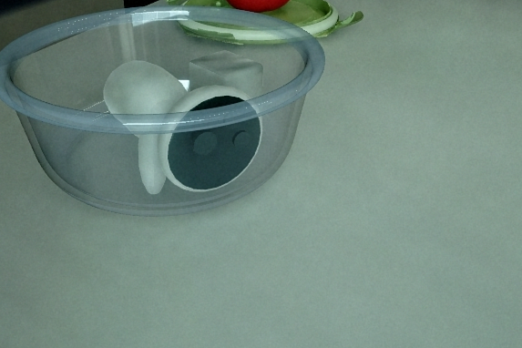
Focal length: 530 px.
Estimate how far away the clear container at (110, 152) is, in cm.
23.3
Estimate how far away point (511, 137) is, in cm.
32.2
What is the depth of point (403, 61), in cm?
43.5
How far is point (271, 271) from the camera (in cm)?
22.4
